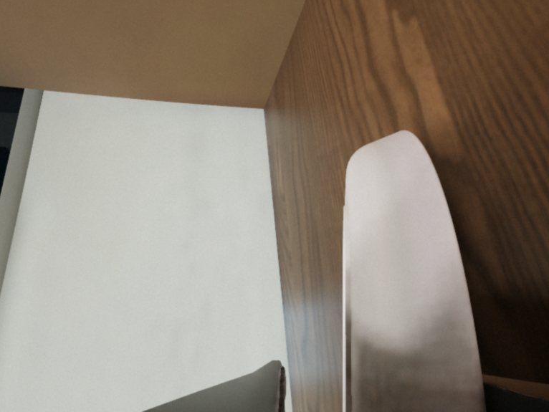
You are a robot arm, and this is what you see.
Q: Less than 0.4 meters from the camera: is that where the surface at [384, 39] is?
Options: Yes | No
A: Yes
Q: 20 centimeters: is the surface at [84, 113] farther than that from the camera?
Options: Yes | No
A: Yes
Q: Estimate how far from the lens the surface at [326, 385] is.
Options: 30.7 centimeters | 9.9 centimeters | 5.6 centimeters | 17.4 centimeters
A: 30.7 centimeters
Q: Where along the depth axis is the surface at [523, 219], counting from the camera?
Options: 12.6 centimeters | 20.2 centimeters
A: 12.6 centimeters
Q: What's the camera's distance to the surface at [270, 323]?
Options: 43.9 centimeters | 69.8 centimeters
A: 43.9 centimeters
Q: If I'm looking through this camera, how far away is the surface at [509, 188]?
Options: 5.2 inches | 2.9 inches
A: 5.2 inches
